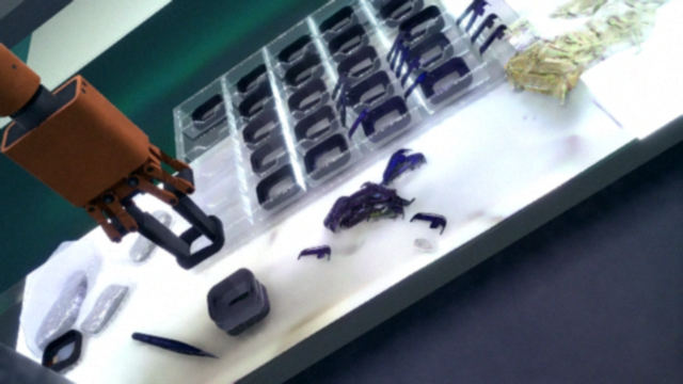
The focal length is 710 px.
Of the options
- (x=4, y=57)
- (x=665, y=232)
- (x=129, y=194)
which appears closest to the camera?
(x=4, y=57)

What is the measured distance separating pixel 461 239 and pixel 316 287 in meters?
0.152

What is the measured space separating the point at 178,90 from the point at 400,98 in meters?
0.464

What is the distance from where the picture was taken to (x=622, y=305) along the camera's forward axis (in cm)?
135.4

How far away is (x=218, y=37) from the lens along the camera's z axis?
1140 millimetres

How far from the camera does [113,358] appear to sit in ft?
2.580

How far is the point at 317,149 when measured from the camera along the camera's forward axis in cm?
79.9

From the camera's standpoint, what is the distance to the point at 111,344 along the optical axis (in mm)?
805

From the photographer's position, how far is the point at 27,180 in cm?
120.1

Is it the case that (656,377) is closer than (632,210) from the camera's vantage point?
Yes

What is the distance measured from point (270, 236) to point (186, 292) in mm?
117

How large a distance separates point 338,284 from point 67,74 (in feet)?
3.146

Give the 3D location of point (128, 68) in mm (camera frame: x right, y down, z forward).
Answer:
(-379, -220, 1259)

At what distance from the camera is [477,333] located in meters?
1.485

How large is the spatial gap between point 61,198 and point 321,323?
0.614 meters

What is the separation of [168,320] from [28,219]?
0.462 metres

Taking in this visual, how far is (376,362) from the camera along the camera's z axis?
5.175 ft

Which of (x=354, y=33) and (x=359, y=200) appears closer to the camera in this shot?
(x=359, y=200)

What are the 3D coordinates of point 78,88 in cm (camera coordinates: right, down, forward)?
(-20.9, -8.3, 56.1)

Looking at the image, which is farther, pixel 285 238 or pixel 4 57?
pixel 285 238

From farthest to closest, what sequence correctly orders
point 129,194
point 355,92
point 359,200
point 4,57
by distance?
point 355,92, point 359,200, point 129,194, point 4,57

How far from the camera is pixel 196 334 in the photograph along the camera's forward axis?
29.03 inches

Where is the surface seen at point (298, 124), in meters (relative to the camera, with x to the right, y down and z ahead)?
(-0.052, -0.081, 0.843)
